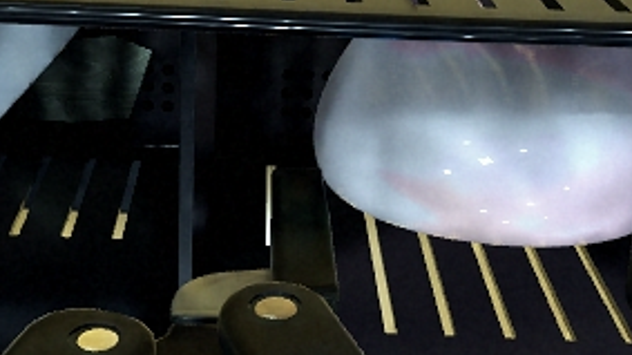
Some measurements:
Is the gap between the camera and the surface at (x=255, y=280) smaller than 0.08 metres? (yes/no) No.
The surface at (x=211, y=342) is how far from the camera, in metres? Estimated at 0.128 metres.
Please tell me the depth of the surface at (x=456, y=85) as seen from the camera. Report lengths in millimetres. Looks like 198 millimetres.
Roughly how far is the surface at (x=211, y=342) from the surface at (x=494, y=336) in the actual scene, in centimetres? Close to 8.5 centimetres.
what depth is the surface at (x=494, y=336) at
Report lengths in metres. It's 0.201 metres away.
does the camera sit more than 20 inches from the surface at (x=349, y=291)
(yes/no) No.
